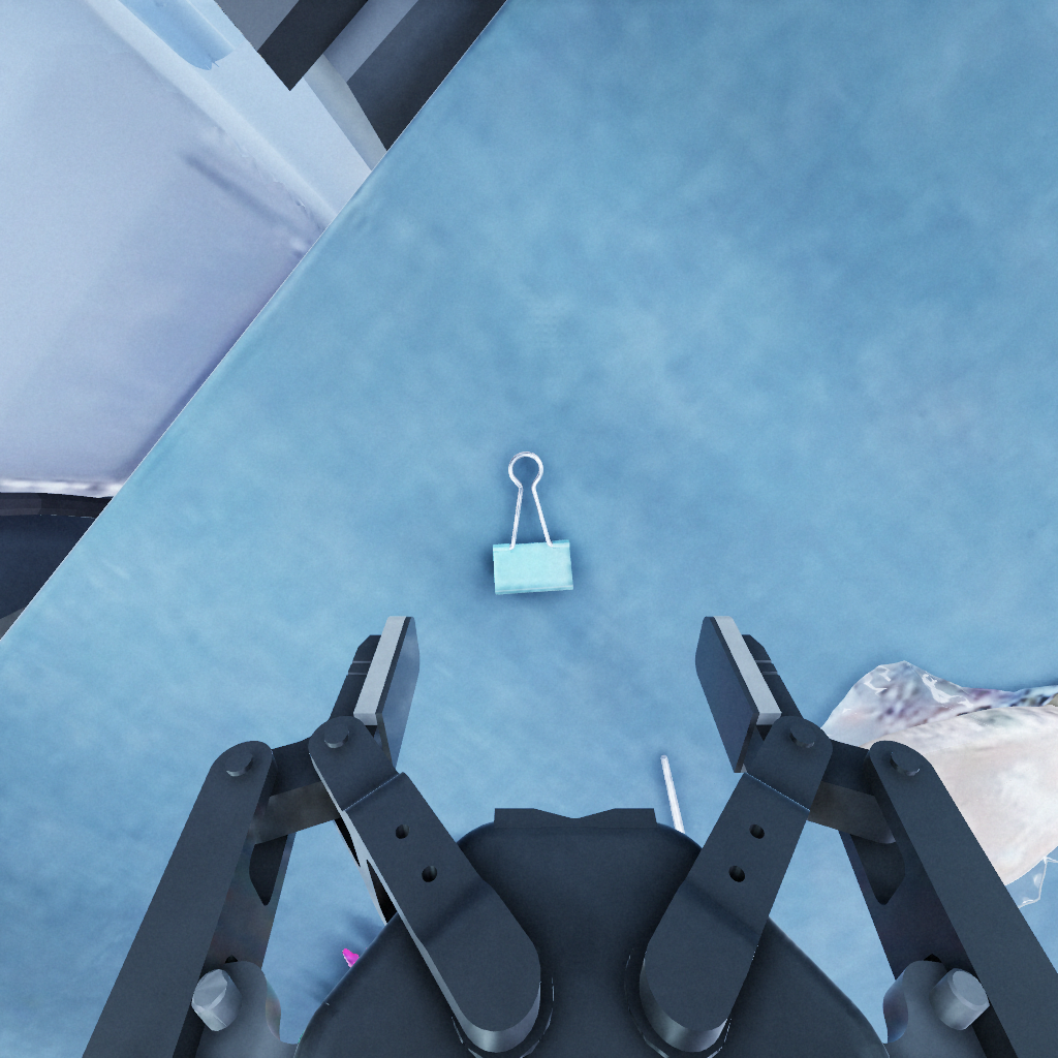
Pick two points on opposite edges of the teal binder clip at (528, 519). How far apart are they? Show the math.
Real size ≈ 5.4 cm
Edges: (524, 451), (534, 591)
Apparent size = sqrt((534 - 524)^2 + (591 - 451)^2) = 140 px
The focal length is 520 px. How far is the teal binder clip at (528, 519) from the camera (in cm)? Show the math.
Depth = focal length * real size / apparent size = 520 * 5.4 / 140 = 20.1 cm
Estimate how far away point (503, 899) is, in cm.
8.6
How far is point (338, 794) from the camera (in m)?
0.101
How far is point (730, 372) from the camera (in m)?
0.193
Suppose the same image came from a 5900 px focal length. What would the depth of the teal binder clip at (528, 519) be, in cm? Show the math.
Depth = focal length * real size / apparent size = 5900 * 5.4 / 140 = 227.6 cm
